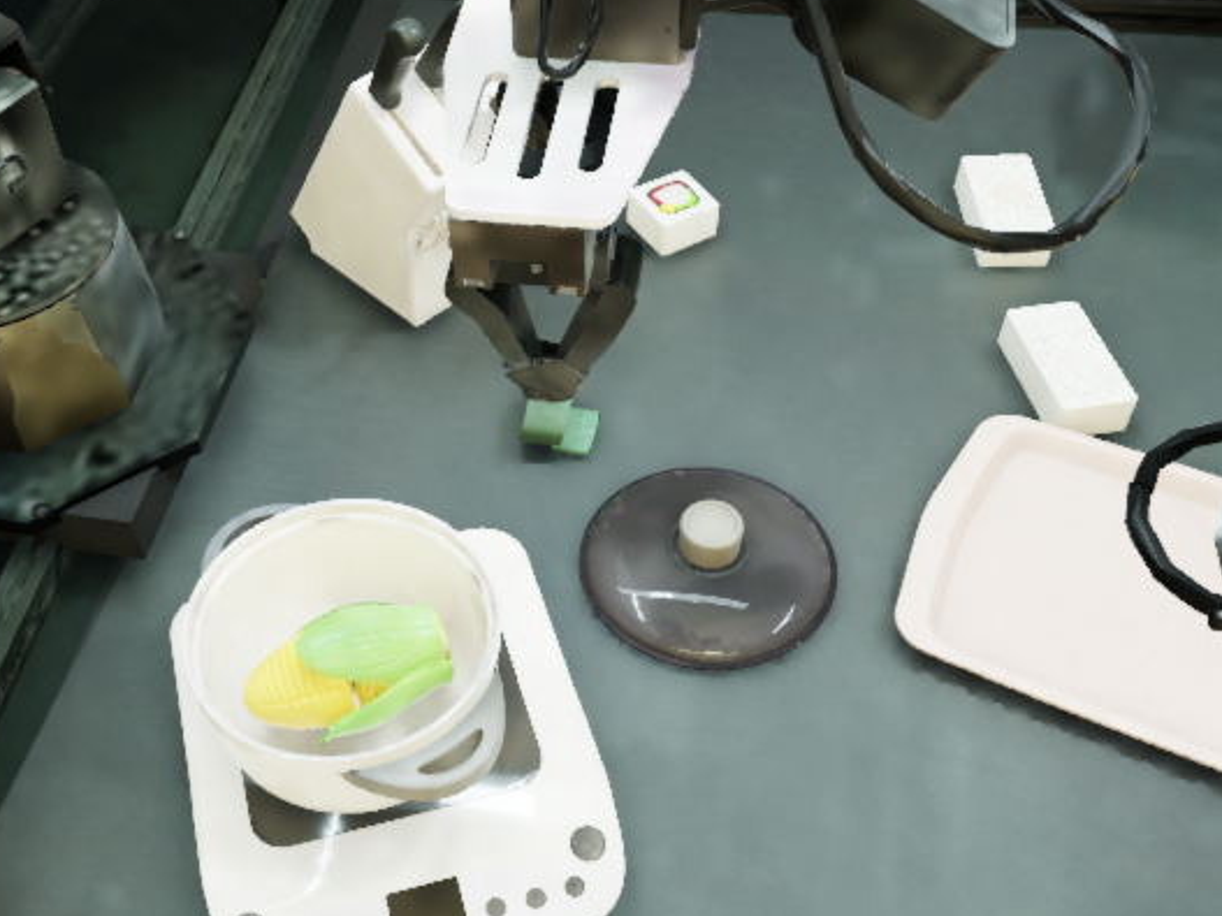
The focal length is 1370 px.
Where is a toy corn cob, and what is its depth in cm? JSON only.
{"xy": [367, 638], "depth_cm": 51.1}
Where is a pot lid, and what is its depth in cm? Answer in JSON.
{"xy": [701, 573], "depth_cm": 60.1}
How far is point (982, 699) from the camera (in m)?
0.569
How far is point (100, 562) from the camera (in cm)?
64.6
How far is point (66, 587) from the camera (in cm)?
63.8
